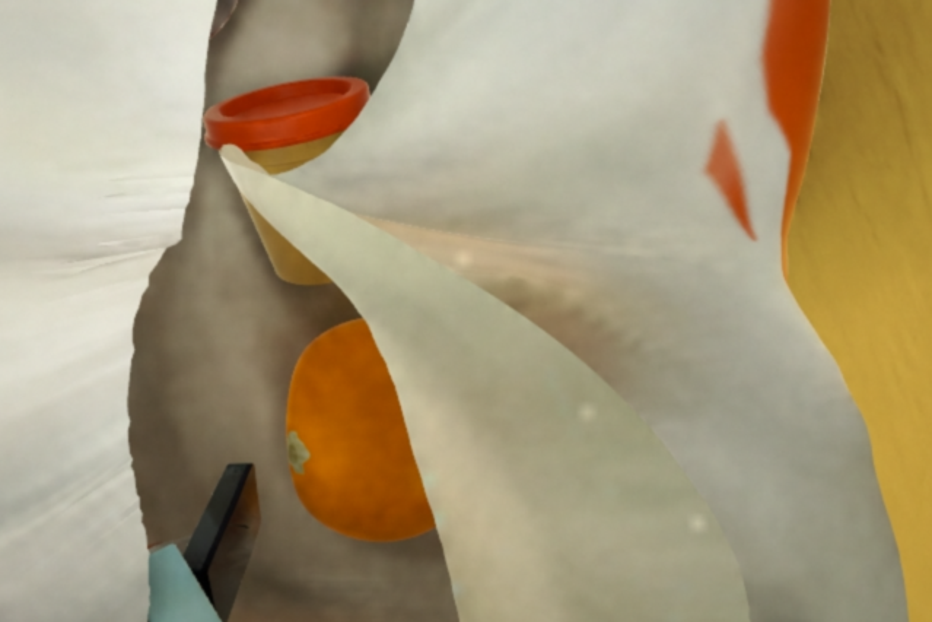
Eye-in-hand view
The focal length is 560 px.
Which of the two, the spot at <285, 291> or the spot at <263, 127>, is closer to the fingers of the gripper? the spot at <285, 291>
